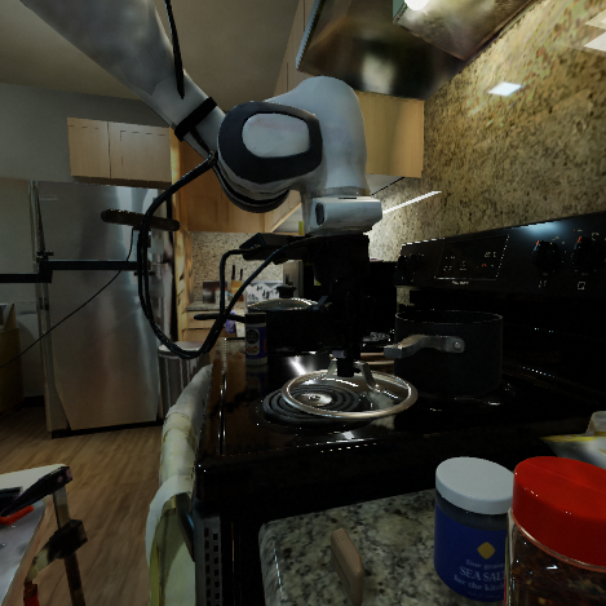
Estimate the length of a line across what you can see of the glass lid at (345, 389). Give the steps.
Real size ≈ 17.2 cm
Edges: (283, 386), (417, 394)
Size in pixels = √((417 - 283)² + (394 - 386)²) = 134 px
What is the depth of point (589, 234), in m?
0.576
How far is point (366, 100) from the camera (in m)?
1.151
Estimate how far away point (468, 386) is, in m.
0.537
